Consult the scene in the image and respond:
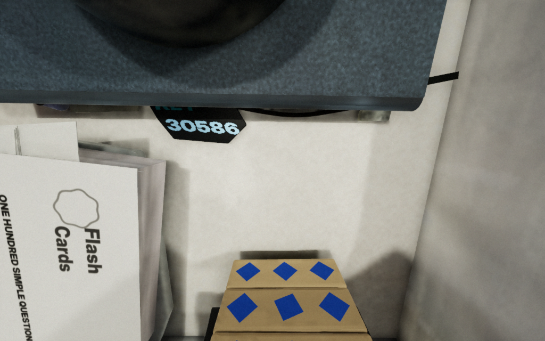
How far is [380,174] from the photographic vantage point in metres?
0.100

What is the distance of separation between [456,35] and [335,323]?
0.447 feet

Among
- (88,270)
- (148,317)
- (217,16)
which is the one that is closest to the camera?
(217,16)

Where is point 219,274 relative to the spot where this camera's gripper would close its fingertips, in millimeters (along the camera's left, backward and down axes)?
(40, -15, -12)

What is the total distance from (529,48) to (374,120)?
50mm

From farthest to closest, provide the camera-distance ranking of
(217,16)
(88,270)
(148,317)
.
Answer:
(148,317) → (88,270) → (217,16)

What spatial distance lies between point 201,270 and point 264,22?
0.431 ft

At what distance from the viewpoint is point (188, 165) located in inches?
3.87

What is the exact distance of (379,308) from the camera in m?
0.121

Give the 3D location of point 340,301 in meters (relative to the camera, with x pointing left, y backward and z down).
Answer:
(-0.028, -0.075, 0.054)

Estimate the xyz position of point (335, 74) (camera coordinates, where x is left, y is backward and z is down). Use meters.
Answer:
(-0.023, -0.065, -0.035)

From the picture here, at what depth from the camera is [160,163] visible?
0.085 m

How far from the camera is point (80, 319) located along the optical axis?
0.077m

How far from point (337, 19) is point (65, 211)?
0.387 feet

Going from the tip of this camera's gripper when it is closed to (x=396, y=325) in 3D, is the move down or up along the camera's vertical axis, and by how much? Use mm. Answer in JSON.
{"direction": "down", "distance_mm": 29}

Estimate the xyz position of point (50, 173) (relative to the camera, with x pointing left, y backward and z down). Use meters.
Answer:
(0.077, -0.063, 0.001)

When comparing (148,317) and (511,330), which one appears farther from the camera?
(148,317)

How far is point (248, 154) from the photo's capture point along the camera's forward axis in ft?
0.319

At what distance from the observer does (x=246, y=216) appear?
0.345 feet

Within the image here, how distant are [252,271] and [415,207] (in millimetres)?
98

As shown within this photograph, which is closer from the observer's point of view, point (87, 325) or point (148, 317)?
point (87, 325)

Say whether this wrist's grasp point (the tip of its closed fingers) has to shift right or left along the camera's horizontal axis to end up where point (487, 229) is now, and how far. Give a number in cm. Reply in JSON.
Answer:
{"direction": "right", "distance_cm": 8.1}

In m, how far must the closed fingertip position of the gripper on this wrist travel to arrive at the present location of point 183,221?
0.076

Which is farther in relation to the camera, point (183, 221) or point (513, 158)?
point (183, 221)

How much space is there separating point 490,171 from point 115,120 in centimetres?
17.2

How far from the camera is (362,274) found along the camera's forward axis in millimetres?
115

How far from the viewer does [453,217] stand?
88 mm
